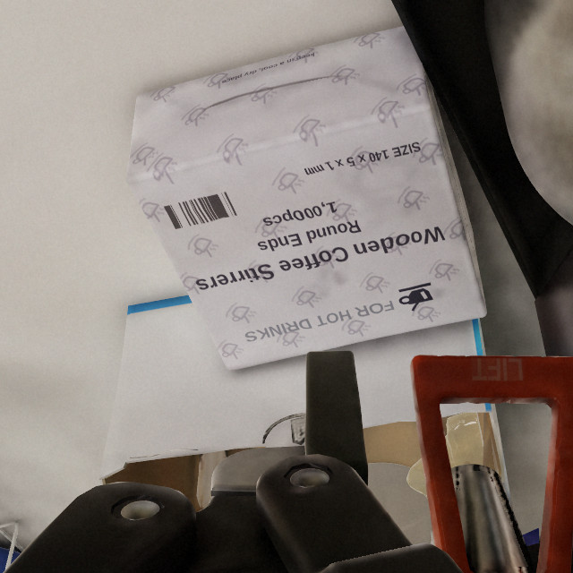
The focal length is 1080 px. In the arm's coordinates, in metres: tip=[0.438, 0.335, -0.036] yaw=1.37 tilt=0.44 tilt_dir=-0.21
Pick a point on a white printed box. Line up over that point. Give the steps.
White printed box: pixel (276, 237)
Where the gripper would land: (492, 372)
Offset right in the picture ≈ -0.043 m
Offset up in the picture ≈ -0.222 m (measured in the arm's xy plane; from this camera angle, the point appears above the landing spot)
Picture right, in the arm's axes = (cos(yaw), sin(yaw)) = (cos(1.37), sin(1.37)) = (0.199, 0.980)
Picture up, in the arm's axes = (-sin(yaw), cos(yaw)) = (-0.980, 0.199)
Move = offset right · picture right + offset up · picture up = -0.043 · (0.199, 0.980) + (-0.222) · (-0.980, 0.199) = (0.209, -0.086) m
Target = tip + move = (0.438, 0.335) + (0.209, -0.086) = (0.647, 0.249) m
Distance to move = √(0.209² + (-0.086)²) = 0.226 m
Lined up already (within 0.02 m)? 0.226 ≥ 0.02, so no
